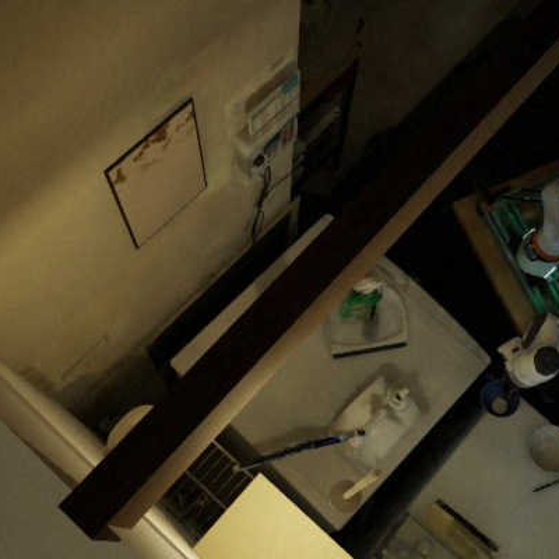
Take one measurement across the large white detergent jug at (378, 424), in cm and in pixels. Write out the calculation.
Physical size ≈ 15.7 cm
Opposite edges: (353, 399), (396, 442)
Size in pixels = √((396 − 353)² + (442 − 399)²) = 61 px
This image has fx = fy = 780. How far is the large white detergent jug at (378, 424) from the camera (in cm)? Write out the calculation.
Depth = focal length × physical size / size in pixels = 780 × 15.7 / 61 = 200.8 cm
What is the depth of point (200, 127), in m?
1.657
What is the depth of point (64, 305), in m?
1.736
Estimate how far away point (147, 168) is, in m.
1.582
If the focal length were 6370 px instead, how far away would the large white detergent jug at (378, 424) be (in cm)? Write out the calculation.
Depth = focal length × physical size / size in pixels = 6370 × 15.7 / 61 = 1639.5 cm
